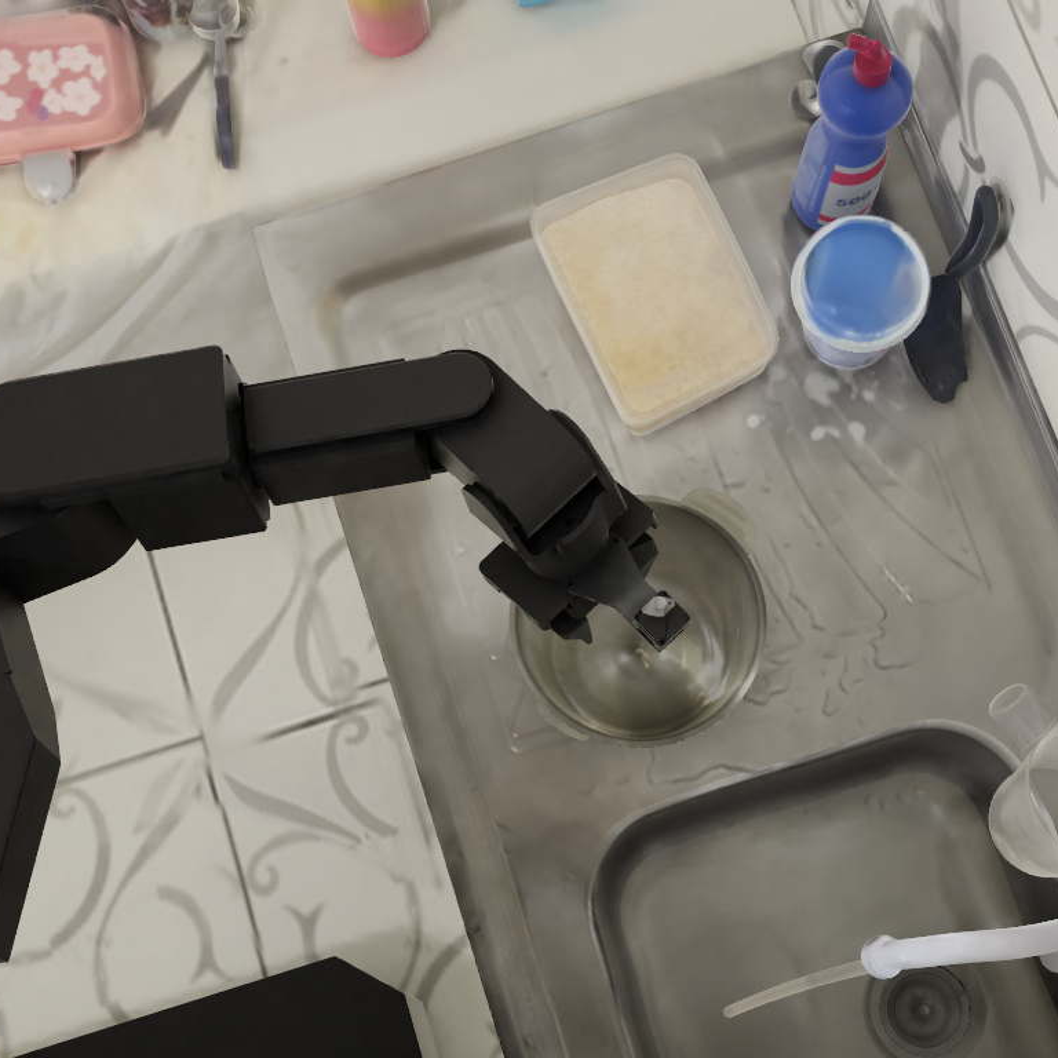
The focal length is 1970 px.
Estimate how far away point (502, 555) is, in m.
1.253
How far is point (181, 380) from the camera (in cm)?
115.7
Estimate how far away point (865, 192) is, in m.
1.578
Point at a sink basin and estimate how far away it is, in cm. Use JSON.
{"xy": [978, 754], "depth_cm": 155.8}
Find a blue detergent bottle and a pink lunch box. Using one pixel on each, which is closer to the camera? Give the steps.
Blue detergent bottle: pixel (830, 192), depth ≈ 157.3 cm
Pink lunch box: pixel (76, 65), depth ≈ 186.2 cm
Comparison: 157.3 < 186.2
Answer: blue detergent bottle
